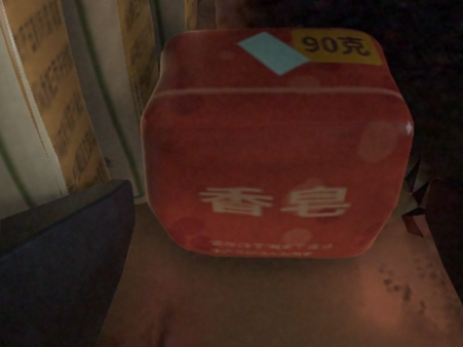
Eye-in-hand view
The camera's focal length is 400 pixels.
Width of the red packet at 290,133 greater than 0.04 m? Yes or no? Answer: Yes
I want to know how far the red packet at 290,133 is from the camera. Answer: 8.4 cm
